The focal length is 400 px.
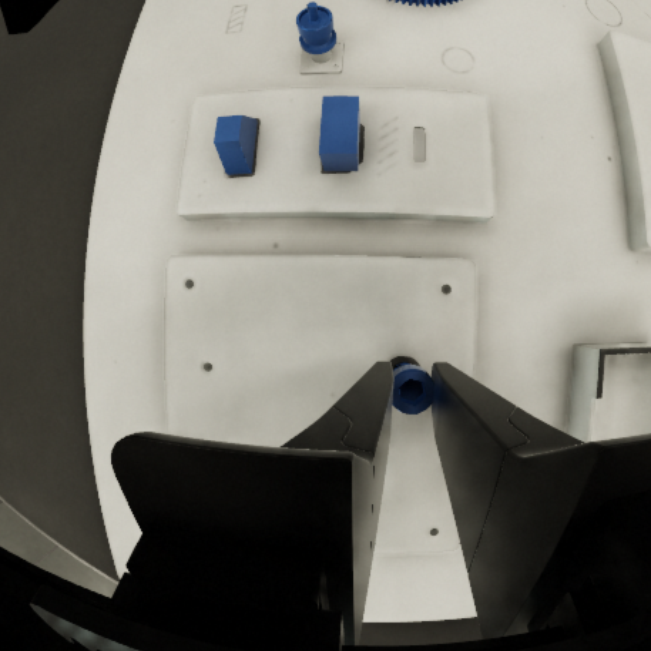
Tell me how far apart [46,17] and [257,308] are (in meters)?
0.260

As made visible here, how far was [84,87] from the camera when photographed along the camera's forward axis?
6.27 inches

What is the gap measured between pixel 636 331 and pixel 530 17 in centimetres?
15.1

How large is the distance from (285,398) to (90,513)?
134 millimetres

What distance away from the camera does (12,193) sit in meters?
0.166

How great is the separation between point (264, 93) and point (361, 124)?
4.1 centimetres

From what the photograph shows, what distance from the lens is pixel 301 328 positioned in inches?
5.28

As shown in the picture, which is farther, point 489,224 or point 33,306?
point 33,306

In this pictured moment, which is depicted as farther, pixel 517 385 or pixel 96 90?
pixel 96 90

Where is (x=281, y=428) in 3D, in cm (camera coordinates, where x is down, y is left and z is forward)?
(3.6, 1.6, 13.6)

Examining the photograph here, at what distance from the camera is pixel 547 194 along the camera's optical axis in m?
0.131

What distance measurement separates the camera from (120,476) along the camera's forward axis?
42 millimetres

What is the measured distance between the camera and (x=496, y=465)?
61mm

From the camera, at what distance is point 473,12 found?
0.426ft

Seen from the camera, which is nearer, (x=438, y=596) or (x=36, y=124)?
(x=438, y=596)

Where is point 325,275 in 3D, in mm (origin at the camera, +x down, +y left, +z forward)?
(-17, 0, 133)

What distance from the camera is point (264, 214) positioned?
13.7 cm
